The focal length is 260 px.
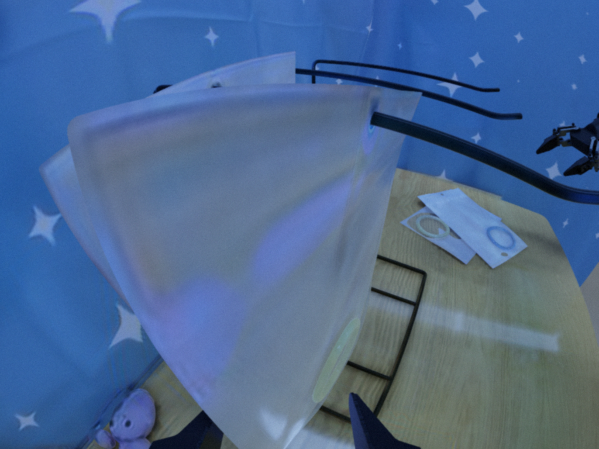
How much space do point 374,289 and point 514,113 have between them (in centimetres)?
29.2

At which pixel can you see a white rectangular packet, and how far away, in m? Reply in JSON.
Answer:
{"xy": [274, 251], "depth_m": 0.053}

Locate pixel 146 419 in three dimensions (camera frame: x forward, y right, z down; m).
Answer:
(0.188, -0.159, 0.203)

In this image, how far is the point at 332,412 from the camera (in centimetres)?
22.3

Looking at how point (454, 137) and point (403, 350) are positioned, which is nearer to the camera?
point (454, 137)

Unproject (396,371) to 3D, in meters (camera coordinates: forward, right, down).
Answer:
(0.258, 0.112, 0.170)

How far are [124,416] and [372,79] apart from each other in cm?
38.1

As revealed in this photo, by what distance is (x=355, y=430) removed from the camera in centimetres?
6.5

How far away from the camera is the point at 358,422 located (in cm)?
6.3

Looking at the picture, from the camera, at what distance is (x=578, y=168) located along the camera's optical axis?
9.78 inches

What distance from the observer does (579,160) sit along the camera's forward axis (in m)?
0.24

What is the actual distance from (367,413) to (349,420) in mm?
209

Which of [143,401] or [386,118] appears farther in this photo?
[143,401]

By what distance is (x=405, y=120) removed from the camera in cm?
7.2

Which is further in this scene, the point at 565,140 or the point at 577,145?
the point at 565,140

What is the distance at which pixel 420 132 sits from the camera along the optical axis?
70mm

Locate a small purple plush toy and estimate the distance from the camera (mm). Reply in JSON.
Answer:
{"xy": [132, 427], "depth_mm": 174}

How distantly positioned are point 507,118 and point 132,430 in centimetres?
42.0

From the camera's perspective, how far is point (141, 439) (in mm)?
171

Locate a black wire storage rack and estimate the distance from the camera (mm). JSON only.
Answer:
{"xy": [501, 165], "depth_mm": 61}
